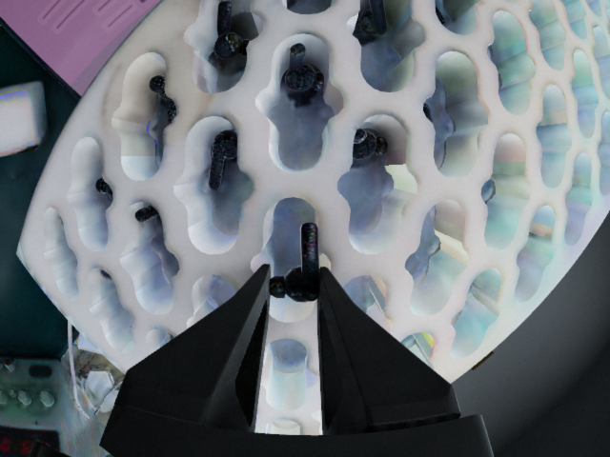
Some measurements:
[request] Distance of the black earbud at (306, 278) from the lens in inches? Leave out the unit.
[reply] 4.1
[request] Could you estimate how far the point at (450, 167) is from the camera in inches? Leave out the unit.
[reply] 5.0
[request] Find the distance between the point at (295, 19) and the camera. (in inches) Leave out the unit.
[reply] 3.5
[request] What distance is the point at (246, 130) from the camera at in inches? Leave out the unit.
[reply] 4.0
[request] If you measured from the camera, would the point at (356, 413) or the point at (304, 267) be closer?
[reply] point at (356, 413)
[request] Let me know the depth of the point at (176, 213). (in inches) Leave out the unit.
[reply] 4.3
